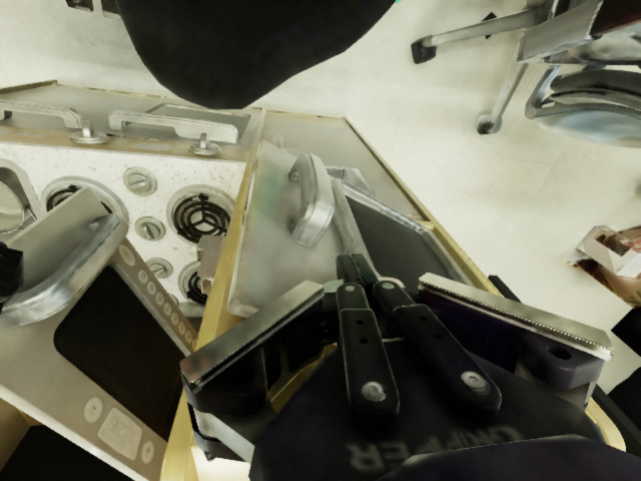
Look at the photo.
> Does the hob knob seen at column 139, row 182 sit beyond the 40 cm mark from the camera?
yes
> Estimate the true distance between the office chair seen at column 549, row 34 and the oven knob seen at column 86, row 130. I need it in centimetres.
I get 80.8 cm.
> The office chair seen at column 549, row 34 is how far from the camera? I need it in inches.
About 20.6 in from the camera.
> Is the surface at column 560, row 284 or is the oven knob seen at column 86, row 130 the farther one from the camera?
The surface at column 560, row 284 is farther.
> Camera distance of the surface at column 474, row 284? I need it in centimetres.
Roughly 32.9 cm from the viewpoint.
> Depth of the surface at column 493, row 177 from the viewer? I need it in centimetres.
The depth is 123.3 cm.
